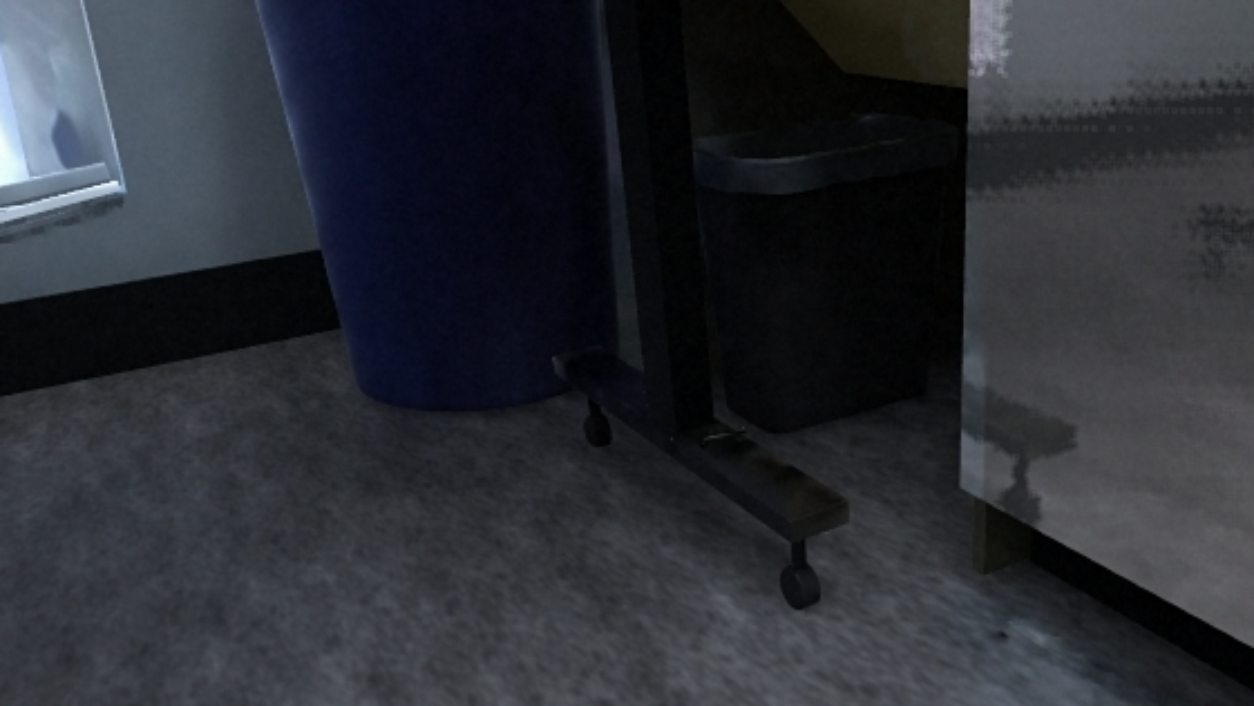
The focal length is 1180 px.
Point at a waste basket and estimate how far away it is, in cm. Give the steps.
Location: (857, 340)
Edge pixels: (819, 118), (862, 413)
Size in pixels = sqrt((862 - 819)**2 + (413 - 118)**2) = 298 px
True size ~ 42.7 cm
Distance from the camera = focal length * true size / size in pixels = 1180 * 42.7 / 298 = 169.1 cm
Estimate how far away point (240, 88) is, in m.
1.972
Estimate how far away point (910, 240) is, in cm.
160.1
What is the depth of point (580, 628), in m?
1.210
